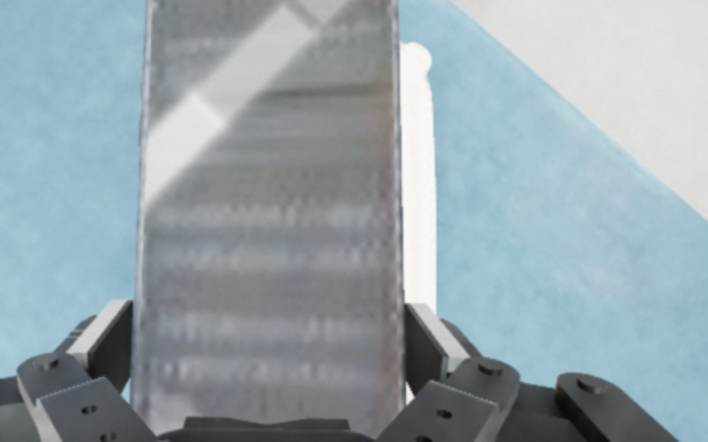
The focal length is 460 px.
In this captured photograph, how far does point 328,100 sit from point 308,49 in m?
0.018

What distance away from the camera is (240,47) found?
0.148 metres

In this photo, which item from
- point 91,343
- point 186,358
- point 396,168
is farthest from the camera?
point 396,168

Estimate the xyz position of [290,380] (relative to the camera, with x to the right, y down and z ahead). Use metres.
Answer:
(-0.019, 0.048, 0.134)

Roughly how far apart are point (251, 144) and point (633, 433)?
0.115 metres

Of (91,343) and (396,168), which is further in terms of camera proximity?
(396,168)

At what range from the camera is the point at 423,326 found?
130 mm

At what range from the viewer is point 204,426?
8.0cm

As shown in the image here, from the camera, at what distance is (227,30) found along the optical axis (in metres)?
0.148

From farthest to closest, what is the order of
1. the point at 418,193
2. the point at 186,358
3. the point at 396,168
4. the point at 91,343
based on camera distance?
the point at 418,193, the point at 396,168, the point at 186,358, the point at 91,343

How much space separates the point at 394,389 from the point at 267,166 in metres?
0.078

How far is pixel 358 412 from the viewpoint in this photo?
13.6 centimetres

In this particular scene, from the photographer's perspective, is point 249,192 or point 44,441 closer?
point 44,441

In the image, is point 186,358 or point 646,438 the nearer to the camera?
point 646,438

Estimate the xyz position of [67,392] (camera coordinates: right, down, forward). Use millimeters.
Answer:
(-52, 31, 73)

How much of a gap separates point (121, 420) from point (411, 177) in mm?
174

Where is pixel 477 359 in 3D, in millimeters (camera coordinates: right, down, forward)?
(27, 32, 112)

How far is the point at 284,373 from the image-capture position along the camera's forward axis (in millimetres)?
134

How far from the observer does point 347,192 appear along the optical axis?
0.480 feet

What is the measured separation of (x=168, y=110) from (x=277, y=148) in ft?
0.121

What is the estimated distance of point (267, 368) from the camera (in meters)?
0.133

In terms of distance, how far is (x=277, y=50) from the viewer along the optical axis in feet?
0.491

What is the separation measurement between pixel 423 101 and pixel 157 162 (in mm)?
136
